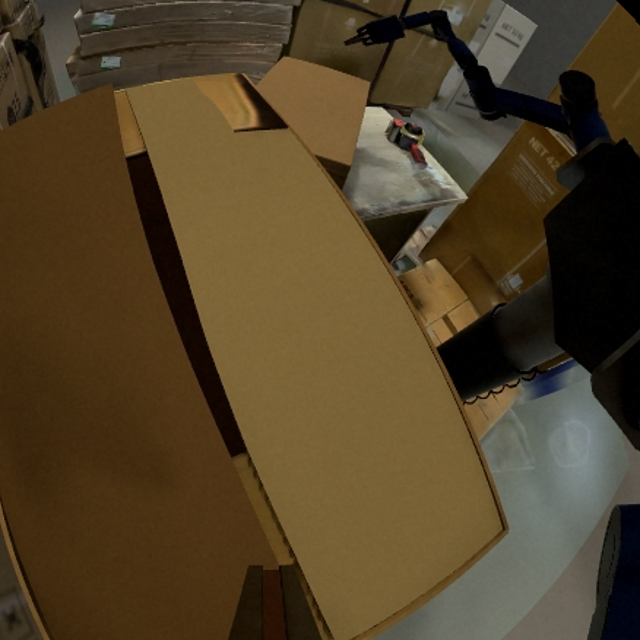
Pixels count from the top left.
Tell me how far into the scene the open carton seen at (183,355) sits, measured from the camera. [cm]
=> 17.8 cm or so.
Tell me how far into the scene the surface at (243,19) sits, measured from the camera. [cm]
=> 110.9 cm or so.
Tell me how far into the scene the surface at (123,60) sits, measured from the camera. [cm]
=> 106.7 cm or so.
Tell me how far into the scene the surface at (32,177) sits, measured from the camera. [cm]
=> 21.0 cm or so.
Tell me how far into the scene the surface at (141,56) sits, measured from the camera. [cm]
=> 109.2 cm or so.
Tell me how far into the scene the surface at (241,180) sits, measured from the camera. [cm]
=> 26.1 cm or so.
